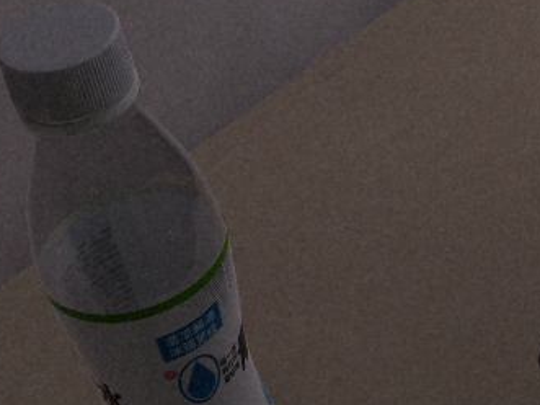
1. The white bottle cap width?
The white bottle cap: about 4.0 cm.
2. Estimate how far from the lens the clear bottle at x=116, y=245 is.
The camera is 54.9 cm from the clear bottle at x=116, y=245.
